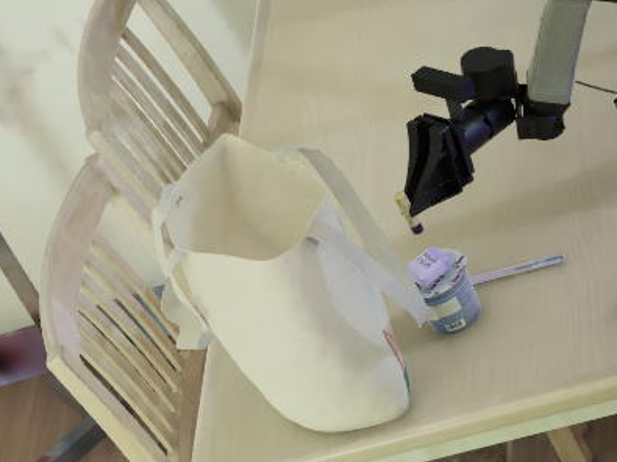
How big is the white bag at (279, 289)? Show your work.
Real size ≈ 42.2 cm
Edges: (193, 162), (372, 425)
Size in pixels = √((372 - 193)² + (425 - 162)²) = 318 px
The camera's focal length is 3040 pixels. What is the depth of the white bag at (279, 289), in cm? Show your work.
Depth = focal length · real size / size in pixels = 3040 · 42.2 / 318 = 403.4 cm
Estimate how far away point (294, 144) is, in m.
4.568
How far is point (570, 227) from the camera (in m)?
4.129
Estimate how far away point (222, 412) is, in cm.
417.3
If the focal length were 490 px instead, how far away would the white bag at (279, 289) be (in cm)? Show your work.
Depth = focal length · real size / size in pixels = 490 · 42.2 / 318 = 65.0 cm
